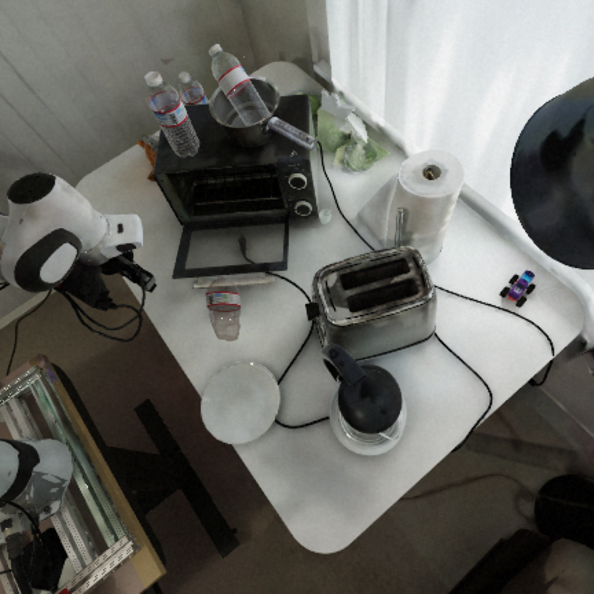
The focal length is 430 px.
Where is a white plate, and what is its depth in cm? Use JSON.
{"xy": [233, 414], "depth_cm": 91.9}
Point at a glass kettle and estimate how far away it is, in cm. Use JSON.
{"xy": [366, 414], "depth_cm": 69.0}
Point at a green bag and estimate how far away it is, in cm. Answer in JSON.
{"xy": [337, 138], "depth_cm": 117.3}
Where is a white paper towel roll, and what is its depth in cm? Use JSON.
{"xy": [424, 235], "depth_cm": 88.8}
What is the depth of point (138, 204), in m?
1.20
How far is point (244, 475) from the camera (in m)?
1.58
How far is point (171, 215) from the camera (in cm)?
116.8
